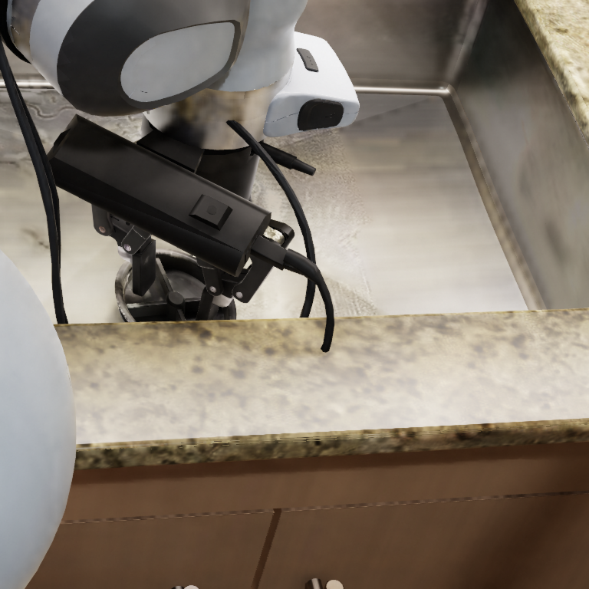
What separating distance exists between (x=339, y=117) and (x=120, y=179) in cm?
14.4

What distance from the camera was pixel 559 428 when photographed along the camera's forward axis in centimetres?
83.5

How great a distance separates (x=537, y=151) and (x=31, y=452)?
2.827ft

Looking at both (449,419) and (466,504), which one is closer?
(449,419)

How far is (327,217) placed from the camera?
1.148 metres

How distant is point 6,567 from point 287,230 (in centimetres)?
64.0

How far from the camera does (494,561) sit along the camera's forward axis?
992mm

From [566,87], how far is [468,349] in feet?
0.969

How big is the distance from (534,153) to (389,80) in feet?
0.604

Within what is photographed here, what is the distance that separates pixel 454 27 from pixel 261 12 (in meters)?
0.472

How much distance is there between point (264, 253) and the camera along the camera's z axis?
829mm

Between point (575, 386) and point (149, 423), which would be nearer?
point (149, 423)

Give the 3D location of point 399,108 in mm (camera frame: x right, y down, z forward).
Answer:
(90, -159, 1252)

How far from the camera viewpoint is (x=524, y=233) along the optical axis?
3.734ft

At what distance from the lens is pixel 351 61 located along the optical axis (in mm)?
1238

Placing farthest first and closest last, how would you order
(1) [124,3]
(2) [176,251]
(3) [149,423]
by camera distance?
(2) [176,251] → (3) [149,423] → (1) [124,3]

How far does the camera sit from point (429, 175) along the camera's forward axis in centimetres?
120.1

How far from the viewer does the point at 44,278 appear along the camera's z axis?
1049mm

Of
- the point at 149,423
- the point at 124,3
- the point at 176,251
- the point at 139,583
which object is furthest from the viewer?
the point at 176,251

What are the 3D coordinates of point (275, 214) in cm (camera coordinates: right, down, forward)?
(-1.5, -6.2, 114.2)

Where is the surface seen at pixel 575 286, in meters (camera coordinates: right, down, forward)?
(0.204, -0.006, 1.063)

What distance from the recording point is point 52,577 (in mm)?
901
